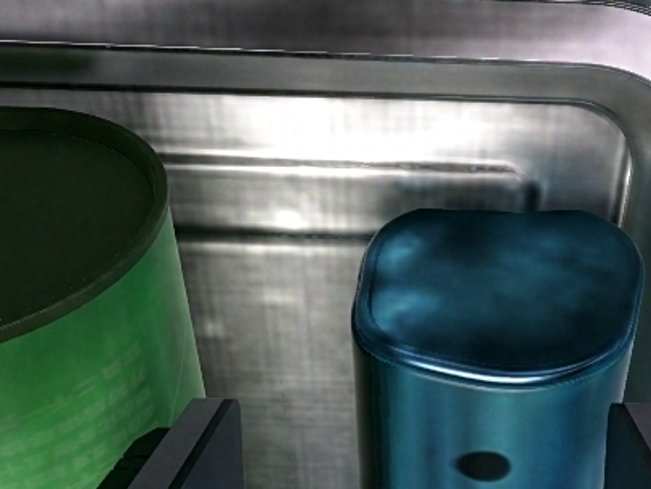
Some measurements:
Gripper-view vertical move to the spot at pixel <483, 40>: Up.
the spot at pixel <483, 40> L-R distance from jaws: 1cm right.
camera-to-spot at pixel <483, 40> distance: 15cm.
